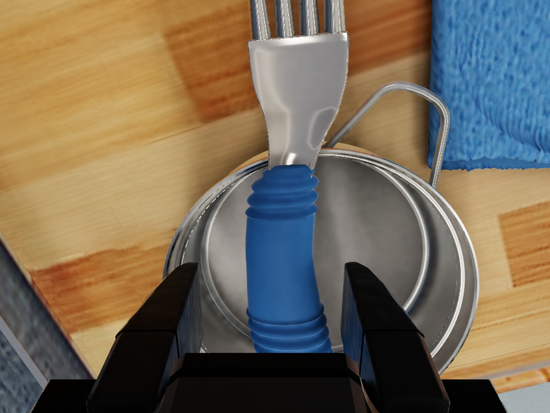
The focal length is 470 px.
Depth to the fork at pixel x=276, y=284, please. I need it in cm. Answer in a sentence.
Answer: Relative to the camera, the fork at pixel x=276, y=284 sits at a depth of 14.0 centimeters.
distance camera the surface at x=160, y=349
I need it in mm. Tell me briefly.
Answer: The surface at x=160, y=349 is at a depth of 104 millimeters.
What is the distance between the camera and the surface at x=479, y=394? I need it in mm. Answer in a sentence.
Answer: From where the picture was taken, the surface at x=479, y=394 is about 104 millimeters away.
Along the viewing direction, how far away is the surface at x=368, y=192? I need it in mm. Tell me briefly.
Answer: The surface at x=368, y=192 is at a depth of 168 millimeters.
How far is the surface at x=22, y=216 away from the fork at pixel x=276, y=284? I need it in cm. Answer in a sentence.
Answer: The direct distance between the surface at x=22, y=216 and the fork at pixel x=276, y=284 works out to 10.4 centimeters.
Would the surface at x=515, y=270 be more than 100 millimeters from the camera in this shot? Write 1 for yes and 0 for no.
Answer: 1
